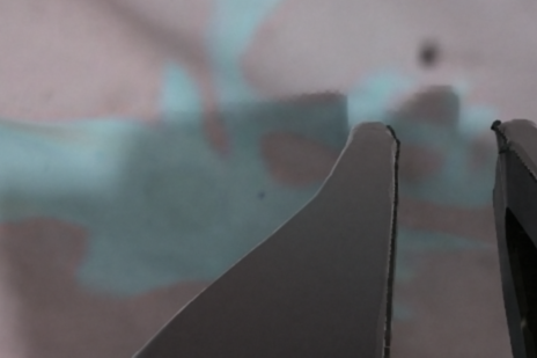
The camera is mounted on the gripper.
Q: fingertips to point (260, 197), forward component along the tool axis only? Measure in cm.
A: 3.1 cm.
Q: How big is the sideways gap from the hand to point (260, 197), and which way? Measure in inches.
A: 1.2 in to the left.
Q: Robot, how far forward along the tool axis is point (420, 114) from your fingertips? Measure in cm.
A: 2.9 cm.
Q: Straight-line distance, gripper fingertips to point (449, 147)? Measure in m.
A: 0.037 m.
